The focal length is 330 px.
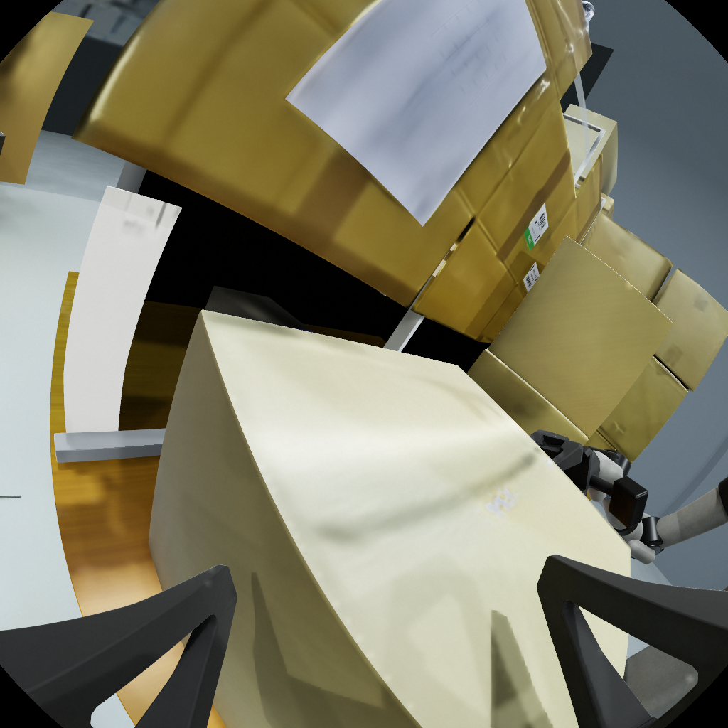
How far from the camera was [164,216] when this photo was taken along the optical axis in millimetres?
193

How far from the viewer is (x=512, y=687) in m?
0.053

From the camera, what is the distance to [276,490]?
0.083 m

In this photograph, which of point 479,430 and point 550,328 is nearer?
point 479,430

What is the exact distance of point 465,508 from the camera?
12.2cm

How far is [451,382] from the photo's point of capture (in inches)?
10.28

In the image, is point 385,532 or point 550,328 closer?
point 385,532

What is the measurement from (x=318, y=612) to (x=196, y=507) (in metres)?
0.088

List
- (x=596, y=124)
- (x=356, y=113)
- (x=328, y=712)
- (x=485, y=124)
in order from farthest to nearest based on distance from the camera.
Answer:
(x=596, y=124)
(x=485, y=124)
(x=356, y=113)
(x=328, y=712)

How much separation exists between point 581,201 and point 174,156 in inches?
31.39

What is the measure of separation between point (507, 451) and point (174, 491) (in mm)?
210

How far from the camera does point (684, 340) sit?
567mm

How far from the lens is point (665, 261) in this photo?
0.602m

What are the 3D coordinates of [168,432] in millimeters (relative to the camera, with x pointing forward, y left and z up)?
(163, 113, -40)

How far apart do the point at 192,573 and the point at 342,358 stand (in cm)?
14.8

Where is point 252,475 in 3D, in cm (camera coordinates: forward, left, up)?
(8.8, 3.3, -3.3)

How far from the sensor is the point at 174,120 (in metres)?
0.130
